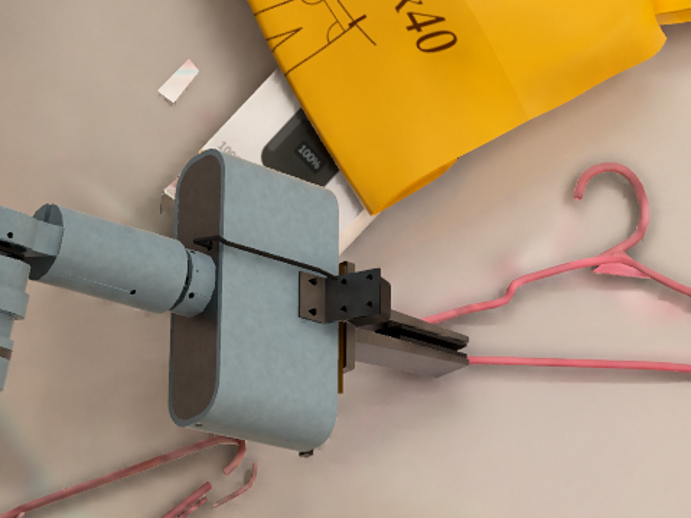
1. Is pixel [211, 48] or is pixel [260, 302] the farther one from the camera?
pixel [211, 48]
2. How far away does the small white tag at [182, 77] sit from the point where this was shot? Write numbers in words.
five feet
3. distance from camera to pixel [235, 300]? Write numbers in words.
four feet
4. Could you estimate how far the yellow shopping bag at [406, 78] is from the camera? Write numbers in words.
five feet
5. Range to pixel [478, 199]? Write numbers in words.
five feet
